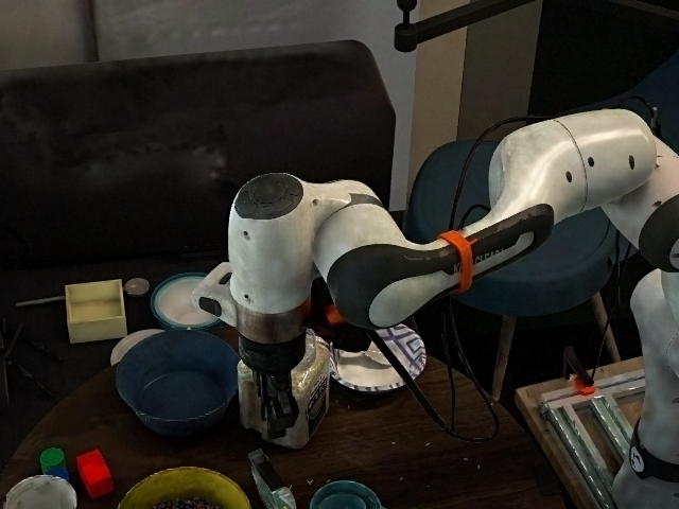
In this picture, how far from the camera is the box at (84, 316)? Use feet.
roughly 10.0 ft
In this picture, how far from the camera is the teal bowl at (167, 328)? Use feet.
roughly 9.6 ft
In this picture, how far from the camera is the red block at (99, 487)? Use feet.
roughly 5.9 ft
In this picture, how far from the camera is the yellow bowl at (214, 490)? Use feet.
roughly 5.8 ft
